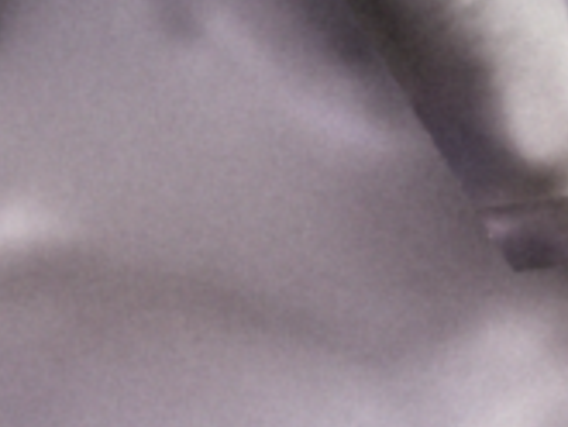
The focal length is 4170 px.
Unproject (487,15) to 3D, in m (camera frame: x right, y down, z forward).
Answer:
(0.020, -0.019, 0.409)

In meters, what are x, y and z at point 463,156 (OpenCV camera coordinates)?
(0.017, -0.005, 0.401)

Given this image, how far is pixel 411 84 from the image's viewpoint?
0.408 meters

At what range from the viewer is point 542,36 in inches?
15.95

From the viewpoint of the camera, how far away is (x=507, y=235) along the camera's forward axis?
15.84 inches

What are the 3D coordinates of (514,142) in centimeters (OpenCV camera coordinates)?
(2.2, -0.7, 40.0)

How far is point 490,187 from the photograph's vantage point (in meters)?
0.399

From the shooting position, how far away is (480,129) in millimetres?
402

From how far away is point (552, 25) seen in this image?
1.330 ft

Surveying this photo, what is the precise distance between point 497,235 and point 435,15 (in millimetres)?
24

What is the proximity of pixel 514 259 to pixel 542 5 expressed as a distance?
0.082 feet

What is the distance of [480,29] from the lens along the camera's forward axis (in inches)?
16.07

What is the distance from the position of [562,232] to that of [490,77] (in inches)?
0.66

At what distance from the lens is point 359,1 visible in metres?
0.415

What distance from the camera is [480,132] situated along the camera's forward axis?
40.2cm
